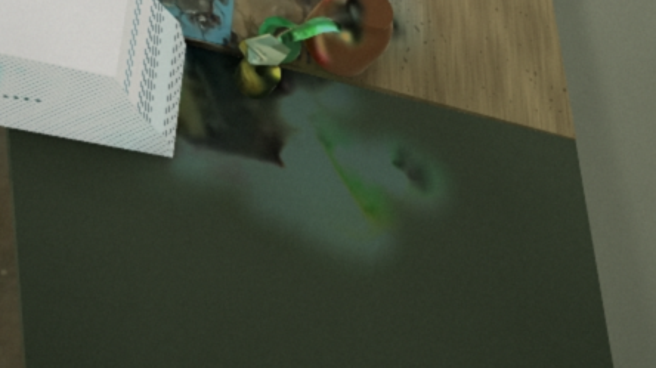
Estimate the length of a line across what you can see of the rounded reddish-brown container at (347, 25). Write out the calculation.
Physical size ≈ 8.3 cm
Edges: (322, 0), (379, 57)
Size in pixels = sqrt((379 - 322)^2 + (57 - 0)^2) = 81 px
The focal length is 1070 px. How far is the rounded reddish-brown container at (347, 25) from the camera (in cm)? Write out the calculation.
Distance from the camera = focal length * physical size / size in pixels = 1070 * 8.3 / 81 = 109.6 cm
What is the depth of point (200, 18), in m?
1.08
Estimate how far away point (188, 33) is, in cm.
106.6
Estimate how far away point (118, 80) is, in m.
0.89
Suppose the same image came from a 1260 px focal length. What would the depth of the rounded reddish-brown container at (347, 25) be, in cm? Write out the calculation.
Distance from the camera = focal length * physical size / size in pixels = 1260 * 8.3 / 81 = 129.1 cm
